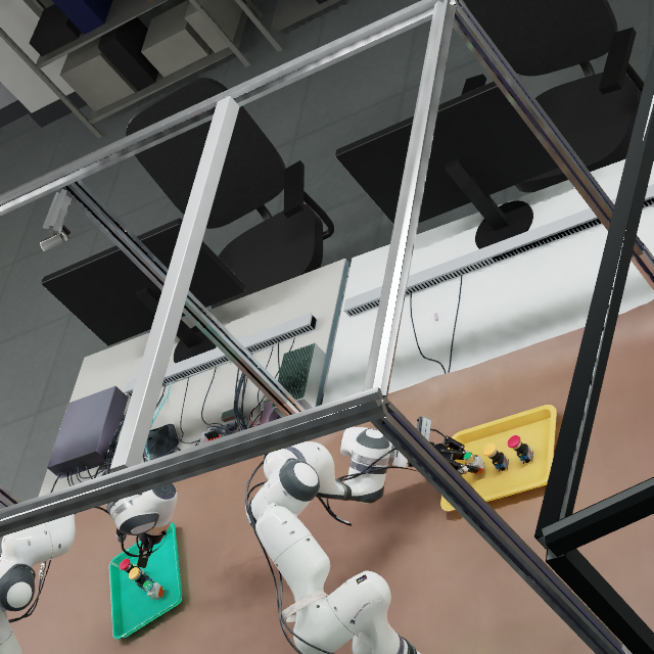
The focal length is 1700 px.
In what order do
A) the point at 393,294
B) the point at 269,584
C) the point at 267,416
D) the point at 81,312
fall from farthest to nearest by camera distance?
the point at 81,312 > the point at 267,416 > the point at 269,584 > the point at 393,294

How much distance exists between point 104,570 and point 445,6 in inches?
89.77

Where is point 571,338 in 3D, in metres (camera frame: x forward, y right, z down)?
(4.570, 0.660, 0.032)

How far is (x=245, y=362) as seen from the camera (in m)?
4.823

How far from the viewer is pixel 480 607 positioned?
4180mm

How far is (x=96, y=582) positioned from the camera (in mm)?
5195

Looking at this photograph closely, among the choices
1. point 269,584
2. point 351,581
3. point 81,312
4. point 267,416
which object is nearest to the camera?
point 351,581

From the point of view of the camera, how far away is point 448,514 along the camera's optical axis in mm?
4458

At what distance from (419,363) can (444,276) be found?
307 mm

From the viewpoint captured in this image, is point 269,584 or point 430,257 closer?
point 269,584

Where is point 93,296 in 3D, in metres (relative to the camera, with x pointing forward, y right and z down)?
(5.624, -0.775, -0.100)

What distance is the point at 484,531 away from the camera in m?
3.241

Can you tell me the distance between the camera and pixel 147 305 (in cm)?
558.6

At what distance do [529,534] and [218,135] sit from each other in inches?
49.60

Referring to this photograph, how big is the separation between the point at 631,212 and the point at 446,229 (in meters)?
2.379

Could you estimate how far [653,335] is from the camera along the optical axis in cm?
441.7

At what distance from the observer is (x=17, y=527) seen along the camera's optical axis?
348.2 cm

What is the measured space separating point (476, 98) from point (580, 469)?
7.527 feet

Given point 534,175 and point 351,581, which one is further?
point 534,175

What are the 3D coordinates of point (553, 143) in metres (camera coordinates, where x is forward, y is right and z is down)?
(4.027, 0.538, -0.436)

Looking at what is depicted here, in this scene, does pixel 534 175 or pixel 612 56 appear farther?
pixel 612 56

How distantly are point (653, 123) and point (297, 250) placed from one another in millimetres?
3241

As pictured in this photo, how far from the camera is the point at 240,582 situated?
4.786m
